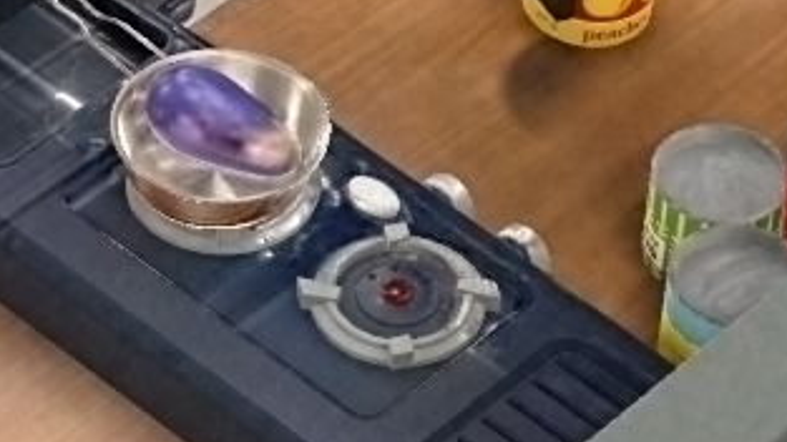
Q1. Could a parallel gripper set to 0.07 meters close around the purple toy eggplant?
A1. Yes.

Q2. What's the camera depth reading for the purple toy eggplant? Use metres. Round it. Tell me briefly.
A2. Around 1.9 meters.

